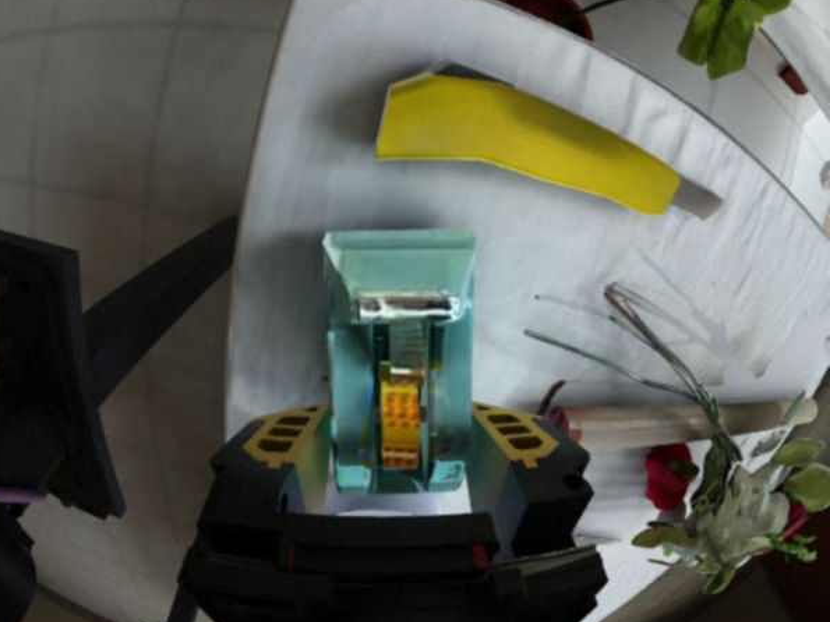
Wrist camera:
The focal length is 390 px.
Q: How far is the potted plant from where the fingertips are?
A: 0.260 meters
